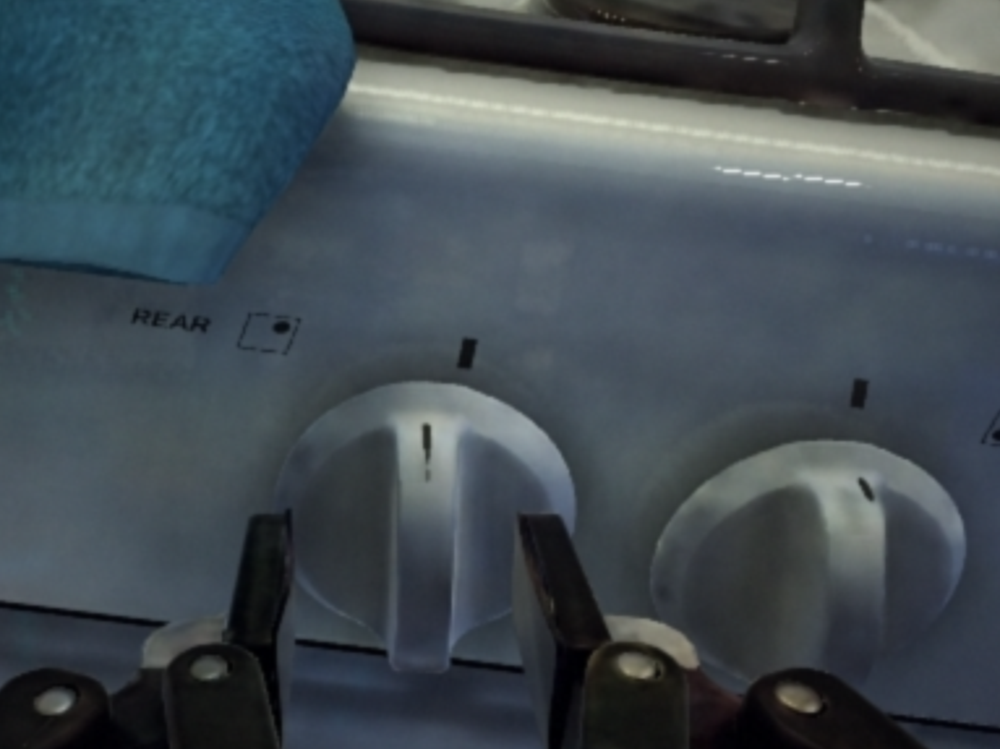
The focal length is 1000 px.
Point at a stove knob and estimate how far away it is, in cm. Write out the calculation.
Pixel: (821, 562)
Endpoints: (707, 662), (908, 462)
Apparent span = sqrt((908 - 707)^2 + (662 - 462)^2) = 284 px
Actual span: about 5.3 cm
Distance from the camera = focal length * actual span / apparent span = 1000 * 5.3 / 284 = 18.7 cm
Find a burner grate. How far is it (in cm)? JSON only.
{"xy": [413, 27], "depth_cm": 20.7}
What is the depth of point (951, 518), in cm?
18.7
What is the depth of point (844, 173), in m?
0.178
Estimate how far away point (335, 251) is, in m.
0.184
